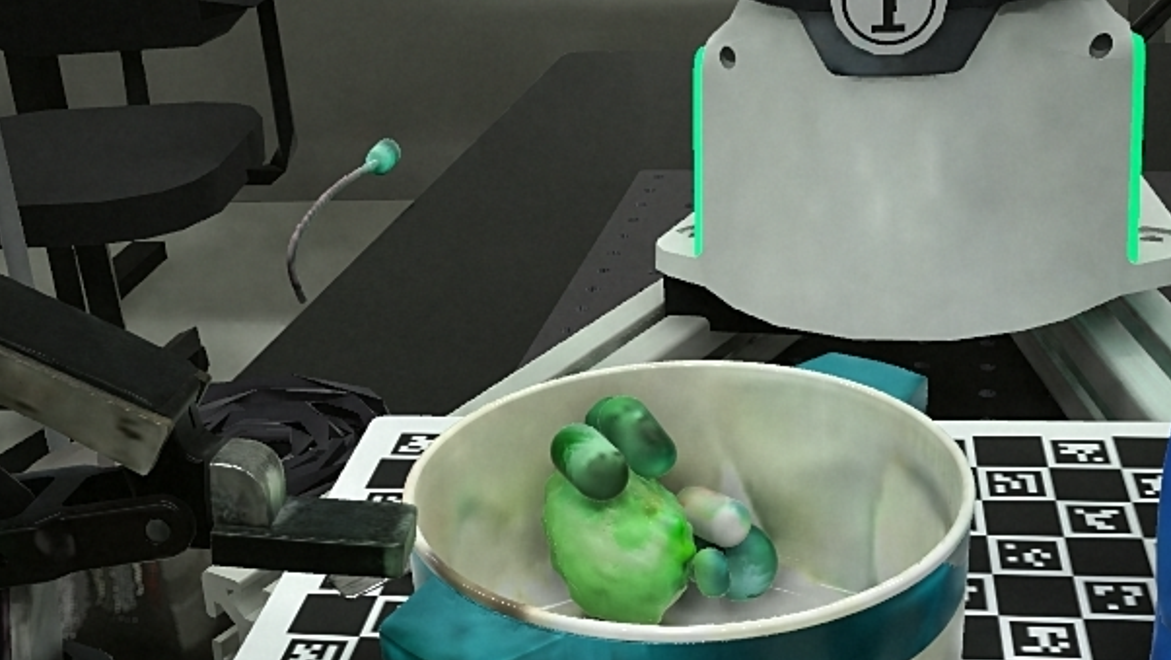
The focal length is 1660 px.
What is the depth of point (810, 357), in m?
0.685
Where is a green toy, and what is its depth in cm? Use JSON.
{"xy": [642, 555], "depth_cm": 39.8}
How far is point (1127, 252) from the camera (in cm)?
55.3
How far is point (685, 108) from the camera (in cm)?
111.4
